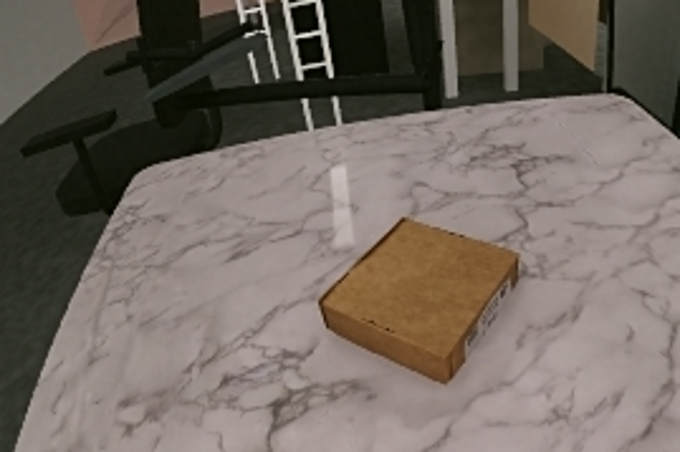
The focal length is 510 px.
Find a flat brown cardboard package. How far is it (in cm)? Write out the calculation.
Position in the image: (456, 281)
Edge pixels: (359, 259), (489, 324)
Size in the image = √((489 - 359)² + (324 - 259)²) = 145 px
Real size ≈ 10.8 cm
Depth = focal length × real size / size in the image = 510 × 10.8 / 145 = 38.0 cm
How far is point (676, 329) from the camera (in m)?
0.341
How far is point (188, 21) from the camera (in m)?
1.196
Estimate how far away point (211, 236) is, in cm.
48.2
